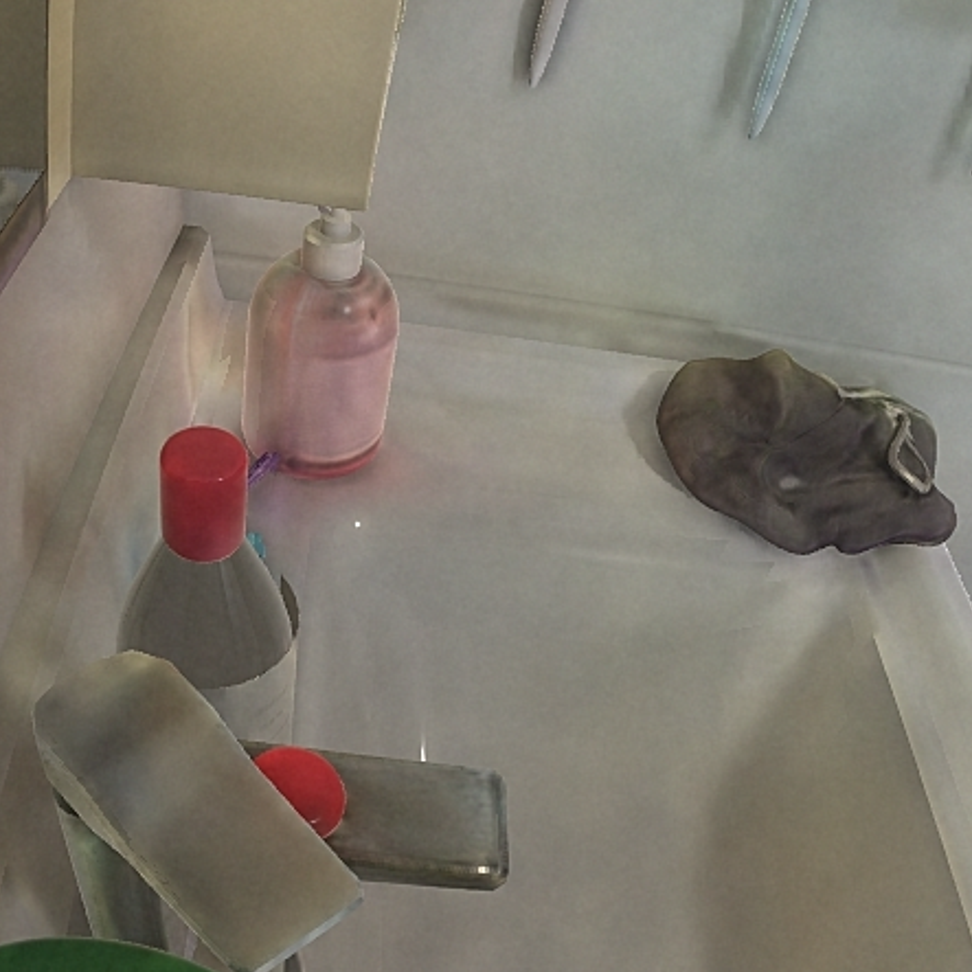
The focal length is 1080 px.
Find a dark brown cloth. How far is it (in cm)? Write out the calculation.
Location: (804, 492)
Edge pixels: (662, 398), (956, 522)
Size in the image = sqrt((956 - 662)^2 + (522 - 398)^2) = 319 px
Physical size ≈ 19.4 cm
Depth = focal length * physical size / size in the image = 1080 * 19.4 / 319 = 65.7 cm
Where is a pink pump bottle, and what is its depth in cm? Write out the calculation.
Location: (328, 420)
Edge pixels: (246, 357), (392, 373)
Size in the image = sqrt((392 - 246)^2 + (373 - 357)^2) = 147 px
Physical size ≈ 7.5 cm
Depth = focal length * physical size / size in the image = 1080 * 7.5 / 147 = 55.1 cm
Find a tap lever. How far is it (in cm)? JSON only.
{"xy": [185, 795], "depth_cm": 23.8}
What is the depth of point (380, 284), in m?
0.53
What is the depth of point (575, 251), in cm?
64.9
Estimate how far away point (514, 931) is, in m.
0.52
